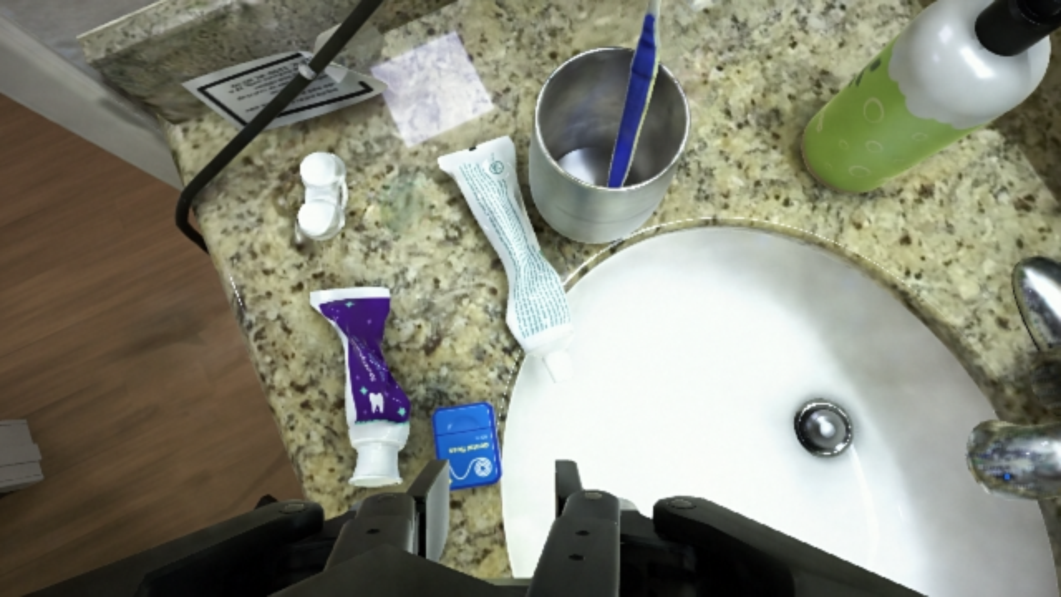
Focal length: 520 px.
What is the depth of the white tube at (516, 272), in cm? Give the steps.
True span ≈ 14.7 cm
Endpoints: (474, 147), (545, 354)
Apparent span = √((545 - 474)² + (354 - 147)²) = 219 px
Depth = focal length · true span / apparent span = 520 · 14.7 / 219 = 34.9 cm
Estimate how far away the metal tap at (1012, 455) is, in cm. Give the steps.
True span ≈ 4.1 cm
Endpoints: (1012, 423), (1012, 500)
Apparent span = 500 - 423 = 77 px
Depth = focal length · true span / apparent span = 520 · 4.1 / 77 = 27.7 cm
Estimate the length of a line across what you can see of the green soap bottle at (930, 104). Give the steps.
True span ≈ 6.3 cm
Endpoints: (880, 53), (962, 137)
Apparent span = √((962 - 880)² + (137 - 53)²) = 117 px
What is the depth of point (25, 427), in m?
1.17
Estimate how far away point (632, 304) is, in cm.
45.8
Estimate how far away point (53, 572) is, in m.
1.12
